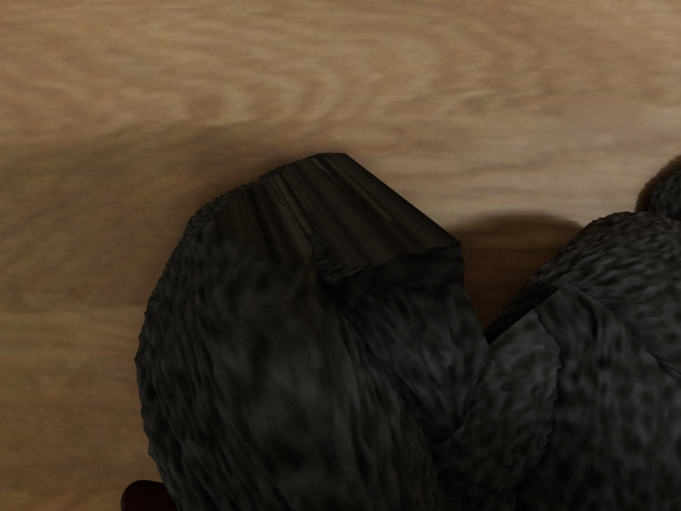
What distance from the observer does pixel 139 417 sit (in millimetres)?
134

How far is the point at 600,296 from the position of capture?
0.269 feet

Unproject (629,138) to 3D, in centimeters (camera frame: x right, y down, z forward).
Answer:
(8.2, -3.3, 13.3)

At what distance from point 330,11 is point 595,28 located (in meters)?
0.075

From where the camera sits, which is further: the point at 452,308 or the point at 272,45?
the point at 272,45

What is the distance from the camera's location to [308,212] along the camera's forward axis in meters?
0.086

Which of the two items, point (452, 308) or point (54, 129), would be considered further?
point (54, 129)

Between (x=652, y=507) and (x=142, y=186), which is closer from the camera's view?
(x=652, y=507)

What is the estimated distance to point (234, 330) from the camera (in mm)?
66

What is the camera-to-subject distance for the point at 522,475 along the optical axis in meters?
0.077

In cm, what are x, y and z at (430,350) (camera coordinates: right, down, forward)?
(1.3, 1.4, 6.9)

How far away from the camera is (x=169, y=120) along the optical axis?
13.3 centimetres

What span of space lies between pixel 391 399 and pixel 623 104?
11.7cm

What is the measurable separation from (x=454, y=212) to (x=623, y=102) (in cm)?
5.7

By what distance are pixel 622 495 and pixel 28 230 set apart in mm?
152

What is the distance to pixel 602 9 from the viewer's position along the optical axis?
0.435 ft

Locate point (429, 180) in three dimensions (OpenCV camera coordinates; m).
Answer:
(0.025, -0.021, 0.133)

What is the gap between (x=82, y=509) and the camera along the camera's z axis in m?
0.134

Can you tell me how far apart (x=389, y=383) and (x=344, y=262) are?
18 millimetres

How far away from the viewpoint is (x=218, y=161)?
133 millimetres

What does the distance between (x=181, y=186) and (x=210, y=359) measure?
3.13 inches
